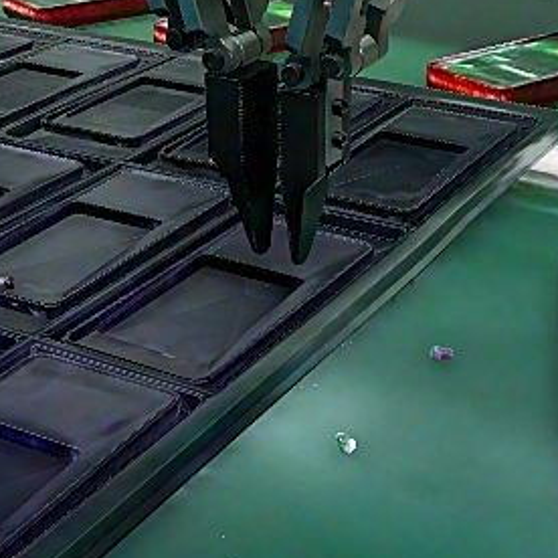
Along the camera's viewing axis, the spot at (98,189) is 0.51m out.
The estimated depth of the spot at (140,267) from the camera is 0.44m.
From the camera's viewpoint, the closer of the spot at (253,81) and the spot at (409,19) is the spot at (253,81).
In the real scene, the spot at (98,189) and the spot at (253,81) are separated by 0.15m, point to point.
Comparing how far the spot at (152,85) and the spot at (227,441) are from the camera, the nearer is the spot at (227,441).
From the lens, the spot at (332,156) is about 0.37m away.
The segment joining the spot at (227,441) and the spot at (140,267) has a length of 0.11m.
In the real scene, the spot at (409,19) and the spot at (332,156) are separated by 0.48m, point to point.
